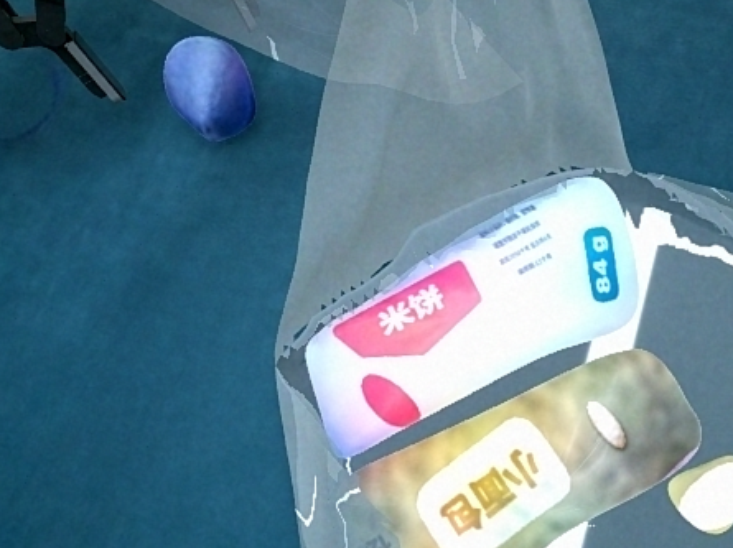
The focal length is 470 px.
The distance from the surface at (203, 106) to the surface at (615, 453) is 303 mm.
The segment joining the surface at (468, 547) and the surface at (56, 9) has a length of 330 mm.
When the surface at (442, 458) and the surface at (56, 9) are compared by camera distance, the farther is the surface at (56, 9).
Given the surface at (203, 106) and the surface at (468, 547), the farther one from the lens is the surface at (203, 106).
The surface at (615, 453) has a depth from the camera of 174 mm.
